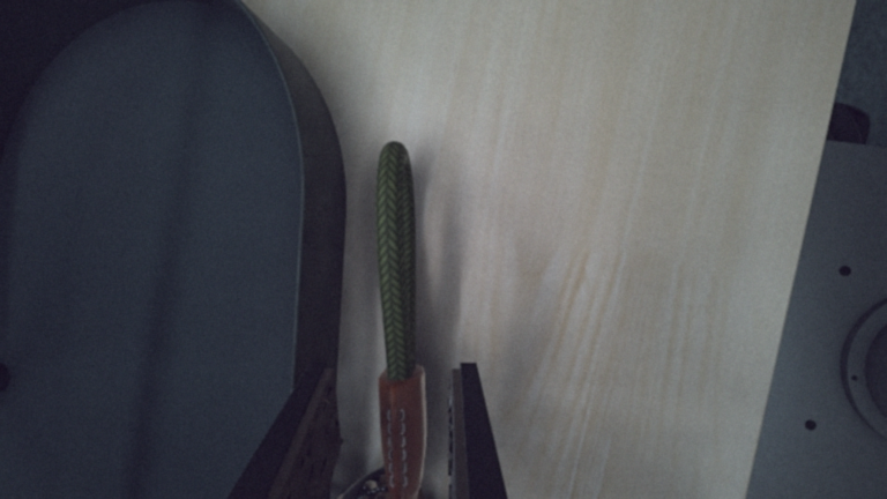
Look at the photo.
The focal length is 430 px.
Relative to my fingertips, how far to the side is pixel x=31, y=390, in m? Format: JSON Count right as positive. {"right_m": -0.148}
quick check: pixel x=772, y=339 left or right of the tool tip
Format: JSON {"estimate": "right"}
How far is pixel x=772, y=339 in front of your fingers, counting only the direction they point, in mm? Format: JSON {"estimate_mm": 15}
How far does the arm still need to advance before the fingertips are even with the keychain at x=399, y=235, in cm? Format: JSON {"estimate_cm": 1.3}
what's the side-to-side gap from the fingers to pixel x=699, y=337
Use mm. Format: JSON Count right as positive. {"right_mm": 86}
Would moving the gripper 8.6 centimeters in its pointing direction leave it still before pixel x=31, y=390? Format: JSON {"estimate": false}
